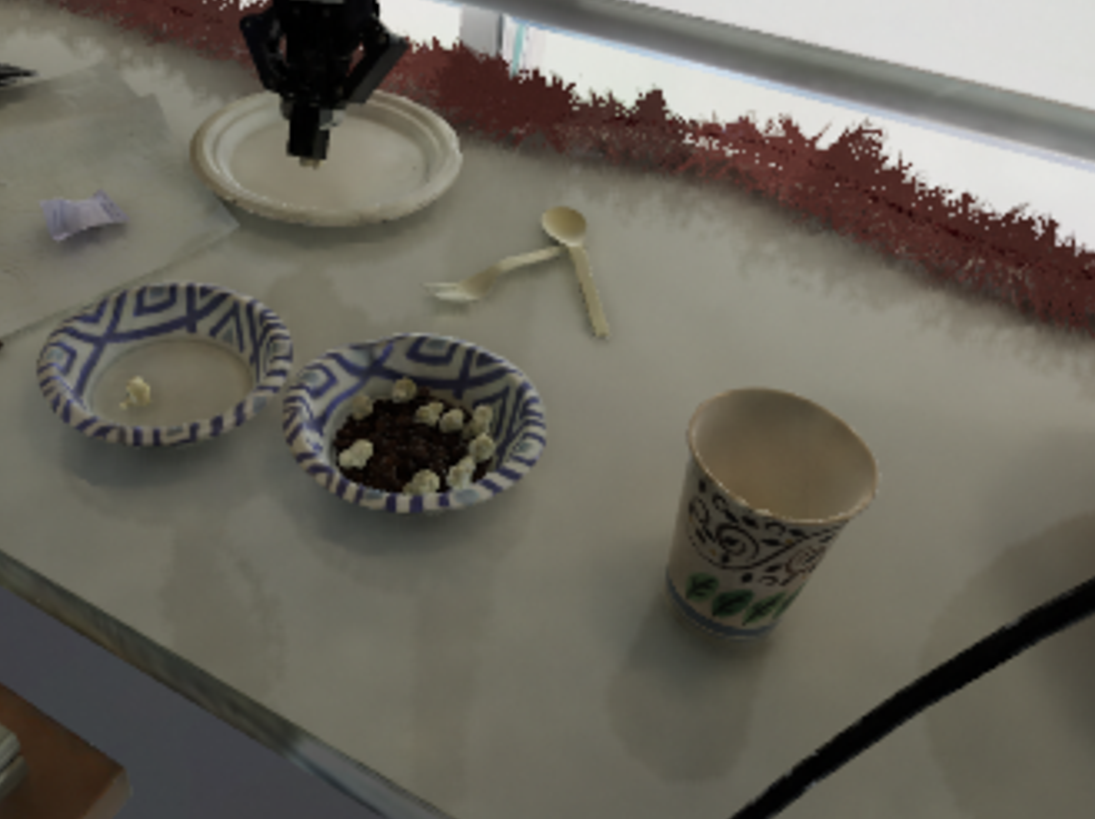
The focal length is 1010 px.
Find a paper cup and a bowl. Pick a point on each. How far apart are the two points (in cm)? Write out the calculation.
Paper cup: at (730, 537), depth ≈ 45.4 cm
Bowl: at (307, 427), depth ≈ 57.8 cm
Difference across the image ≈ 20.5 cm
Depth difference = 57.8 − 45.4 = 12.4 cm
Distance = √(difference across the image² + depth difference²) = √(20.5² + 12.4²) = 24.0 cm
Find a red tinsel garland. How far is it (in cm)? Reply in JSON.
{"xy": [936, 221], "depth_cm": 76.6}
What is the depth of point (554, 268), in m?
0.76
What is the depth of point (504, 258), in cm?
76.4
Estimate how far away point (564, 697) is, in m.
0.49
